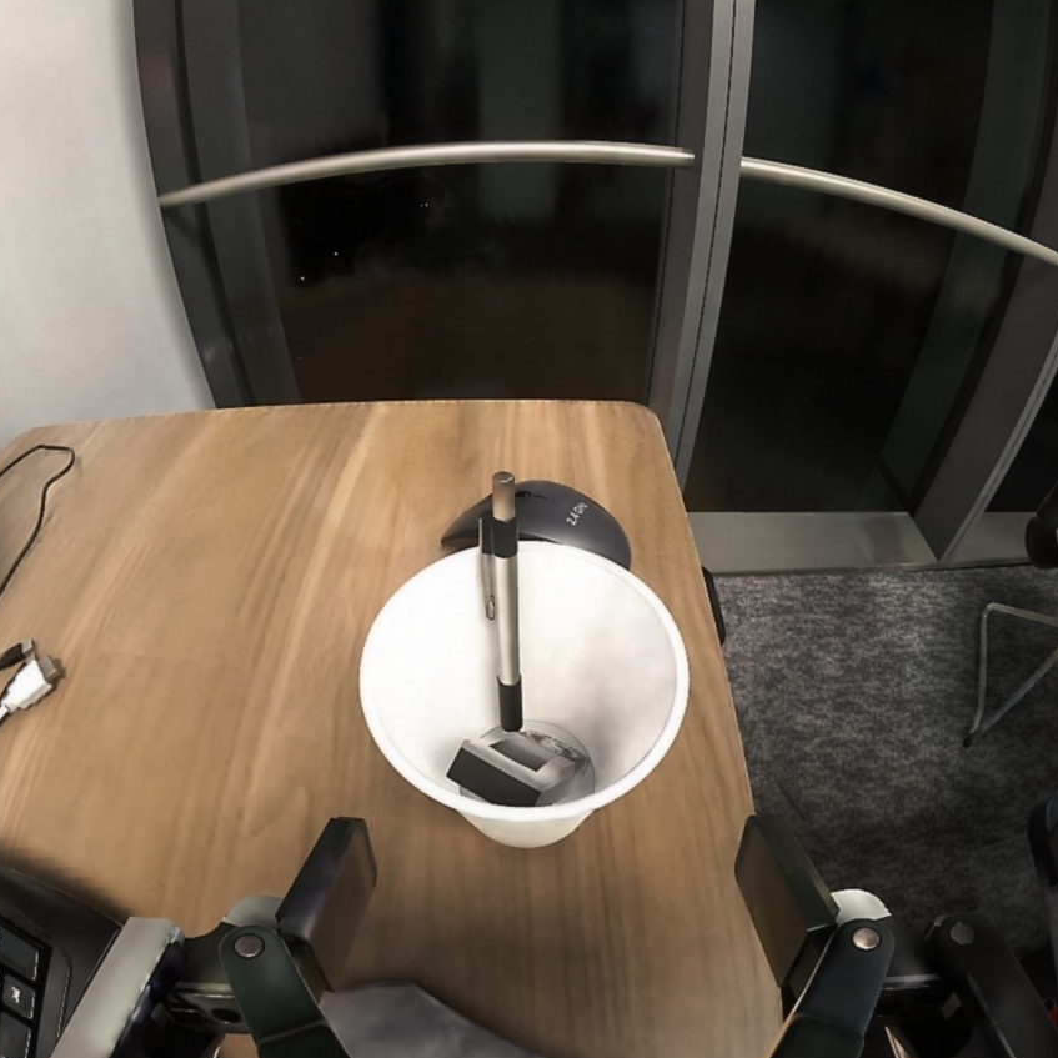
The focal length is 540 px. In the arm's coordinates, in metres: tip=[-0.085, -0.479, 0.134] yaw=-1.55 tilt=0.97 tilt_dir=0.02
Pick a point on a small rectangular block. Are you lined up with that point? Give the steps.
Small rectangular block: pixel (512, 783)
Spot straight below the gripper: (549, 878)
Gap right in the image: about -0.012 m
Gap up in the image: about 0.017 m
Image right, in the arm's axes = (cos(yaw), sin(yaw)) = (cos(-1.55), sin(-1.55)) = (0.021, -1.000)
Image up, in the arm's axes = (-sin(yaw), cos(yaw)) = (1.000, 0.021)
Move = gap right * image right + gap up * image up = -0.012 * (0.021, -1.000) + 0.017 * (1.000, 0.021) = (0.017, 0.012) m
Goal = tip + move = (-0.085, -0.479) + (0.017, 0.012) = (-0.068, -0.467) m
Distance to move = sqrt(0.017^2 + 0.012^2) = 0.021 m
Lined up (within 0.02 m)? 0.021 >= 0.02, so no
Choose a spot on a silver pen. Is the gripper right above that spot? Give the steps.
Silver pen: pixel (511, 717)
Spot straight below the gripper: (549, 878)
Gap right in the image: about -0.015 m
Gap up in the image: about 0.058 m
Image right, in the arm's axes = (cos(yaw), sin(yaw)) = (cos(-1.55), sin(-1.55)) = (0.021, -1.000)
Image up, in the arm's axes = (-sin(yaw), cos(yaw)) = (1.000, 0.021)
Move = gap right * image right + gap up * image up = -0.015 * (0.021, -1.000) + 0.058 * (1.000, 0.021) = (0.058, 0.016) m
Goal = tip + move = (-0.085, -0.479) + (0.058, 0.016) = (-0.027, -0.463) m
Distance to move = sqrt(0.058^2 + 0.016^2) = 0.060 m
Lined up (within 0.02 m)? 0.060 >= 0.02, so no
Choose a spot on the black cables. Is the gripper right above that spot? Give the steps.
Black cables: pixel (18, 656)
Spot straight below the gripper: (549, 878)
Gap right in the image: about -0.344 m
Gap up in the image: about 0.065 m
Image right, in the arm's axes = (cos(yaw), sin(yaw)) = (cos(-1.55), sin(-1.55)) = (0.021, -1.000)
Image up, in the arm's axes = (-sin(yaw), cos(yaw)) = (1.000, 0.021)
Move = gap right * image right + gap up * image up = -0.344 * (0.021, -1.000) + 0.065 * (1.000, 0.021) = (0.058, 0.345) m
Goal = tip + move = (-0.085, -0.479) + (0.058, 0.345) = (-0.027, -0.134) m
Distance to move = sqrt(0.058^2 + 0.345^2) = 0.350 m
Lined up (within 0.02 m)? 0.350 >= 0.02, so no
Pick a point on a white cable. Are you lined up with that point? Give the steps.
White cable: pixel (21, 691)
Spot straight below the gripper: (549, 878)
Gap right in the image: about -0.311 m
Gap up in the image: about 0.040 m
Image right, in the arm's axes = (cos(yaw), sin(yaw)) = (cos(-1.55), sin(-1.55)) = (0.021, -1.000)
Image up, in the arm's axes = (-sin(yaw), cos(yaw)) = (1.000, 0.021)
Move = gap right * image right + gap up * image up = -0.311 * (0.021, -1.000) + 0.040 * (1.000, 0.021) = (0.033, 0.312) m
Goal = tip + move = (-0.085, -0.479) + (0.033, 0.312) = (-0.052, -0.167) m
Distance to move = sqrt(0.033^2 + 0.312^2) = 0.314 m
Lined up (within 0.02 m)? 0.314 >= 0.02, so no
